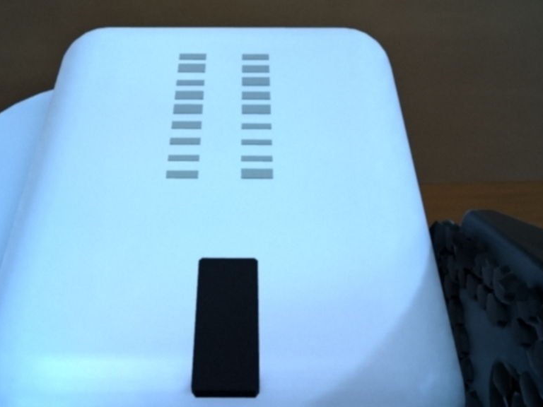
Input: Find the depth of point x=131, y=237. Use mm.
Output: Roughly 65 mm.
Input: Depth estimate for point x=116, y=210, please. Use mm.
Output: Roughly 67 mm.
Input: what is distance of point x=165, y=302 to the camera
Use mm.
Output: Roughly 60 mm.
Input: Quick one: depth of point x=114, y=131? Use mm.
Output: Roughly 74 mm.
Input: Not the pixel distance, the real one: how far is point x=165, y=302 from point x=131, y=237? Use mm.
Output: Roughly 8 mm.
Input: I want to know how far point x=518, y=172 is from the camera. Use mm.
Output: Roughly 167 mm.
Input: How far from the camera would you say point x=53, y=3 is? Use mm.
Output: Roughly 129 mm.
